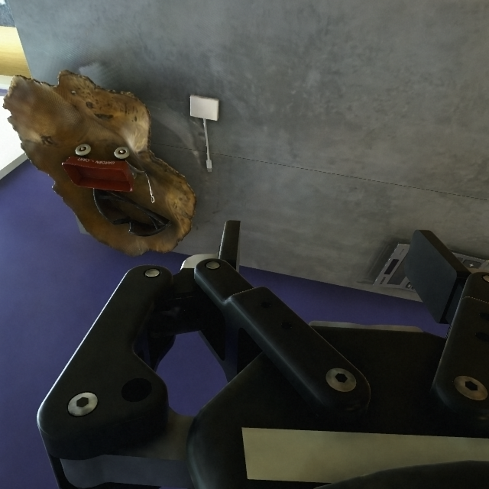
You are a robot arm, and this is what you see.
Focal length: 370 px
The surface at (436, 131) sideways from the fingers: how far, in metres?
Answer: Right: 0.182 metres.
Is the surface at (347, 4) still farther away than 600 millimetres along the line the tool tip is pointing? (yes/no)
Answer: No.
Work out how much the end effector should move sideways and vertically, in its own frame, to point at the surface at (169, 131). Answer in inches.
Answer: Left: 6.4 inches, down: 1.1 inches.
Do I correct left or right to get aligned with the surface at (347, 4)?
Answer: Right.
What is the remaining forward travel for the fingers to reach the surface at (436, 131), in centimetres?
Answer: About 32.0 centimetres.
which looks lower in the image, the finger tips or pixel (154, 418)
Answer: Pixel (154, 418).
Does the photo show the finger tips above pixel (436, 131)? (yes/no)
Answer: No.
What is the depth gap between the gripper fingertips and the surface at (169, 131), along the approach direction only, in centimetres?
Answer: About 38.5 centimetres.
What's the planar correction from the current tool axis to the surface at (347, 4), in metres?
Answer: Right: 0.057 metres, up: 0.117 metres.
